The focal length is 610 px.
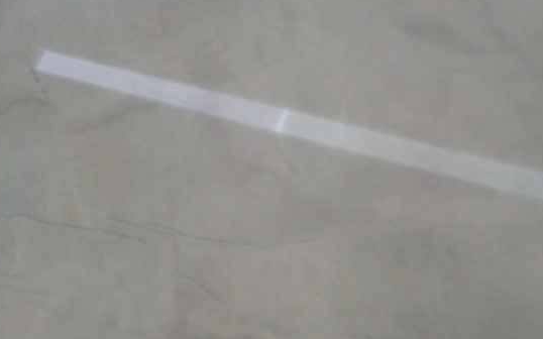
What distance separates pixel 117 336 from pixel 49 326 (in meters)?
0.031

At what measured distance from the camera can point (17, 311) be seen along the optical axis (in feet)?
0.850

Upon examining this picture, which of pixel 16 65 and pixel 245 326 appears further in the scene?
pixel 16 65

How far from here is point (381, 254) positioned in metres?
0.230

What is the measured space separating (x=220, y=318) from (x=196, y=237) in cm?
3.6

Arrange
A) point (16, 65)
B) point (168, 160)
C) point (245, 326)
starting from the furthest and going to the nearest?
point (16, 65)
point (168, 160)
point (245, 326)

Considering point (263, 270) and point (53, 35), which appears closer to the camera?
point (263, 270)

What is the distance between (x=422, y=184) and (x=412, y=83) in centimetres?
4.8

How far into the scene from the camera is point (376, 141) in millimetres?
251

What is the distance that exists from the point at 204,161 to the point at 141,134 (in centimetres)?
3.5

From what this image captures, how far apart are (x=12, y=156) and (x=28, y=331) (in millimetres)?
85

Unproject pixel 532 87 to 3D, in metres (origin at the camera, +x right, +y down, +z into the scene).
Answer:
(0.108, -0.034, 0.244)

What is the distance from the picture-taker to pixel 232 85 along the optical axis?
282 mm

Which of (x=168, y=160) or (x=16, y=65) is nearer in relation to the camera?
(x=168, y=160)

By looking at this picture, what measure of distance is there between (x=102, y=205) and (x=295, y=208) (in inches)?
3.40

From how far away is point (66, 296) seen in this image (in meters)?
0.257

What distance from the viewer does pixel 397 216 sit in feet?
0.772

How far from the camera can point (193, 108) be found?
0.282 meters

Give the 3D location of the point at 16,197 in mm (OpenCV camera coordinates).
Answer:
(-114, 13, 285)

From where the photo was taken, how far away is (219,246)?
9.80 inches

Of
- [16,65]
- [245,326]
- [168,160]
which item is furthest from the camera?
[16,65]

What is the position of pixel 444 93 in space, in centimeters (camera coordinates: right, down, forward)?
(7.3, -3.2, 25.3)

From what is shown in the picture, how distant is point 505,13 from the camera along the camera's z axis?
26.3 centimetres
